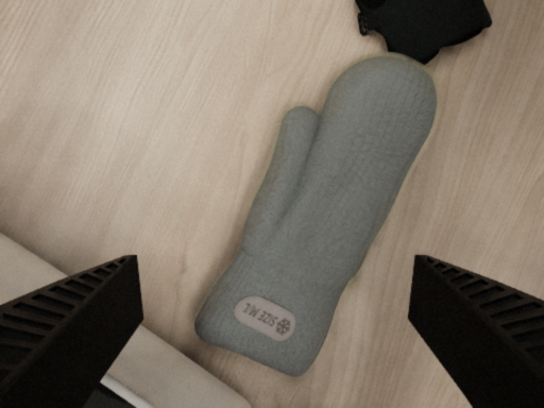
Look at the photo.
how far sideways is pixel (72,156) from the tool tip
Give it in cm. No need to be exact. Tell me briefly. About 13 centimeters left, I think.
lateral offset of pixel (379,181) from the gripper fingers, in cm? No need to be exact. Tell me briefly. 7 centimeters right.
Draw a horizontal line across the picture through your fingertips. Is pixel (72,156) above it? Yes.
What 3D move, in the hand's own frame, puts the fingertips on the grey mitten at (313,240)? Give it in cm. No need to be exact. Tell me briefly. Go 2 centimeters right, 1 centimeter down and 5 centimeters forward.
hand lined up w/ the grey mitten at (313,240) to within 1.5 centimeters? no
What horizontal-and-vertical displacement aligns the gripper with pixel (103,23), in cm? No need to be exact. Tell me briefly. Just 11 centimeters left and 12 centimeters up.
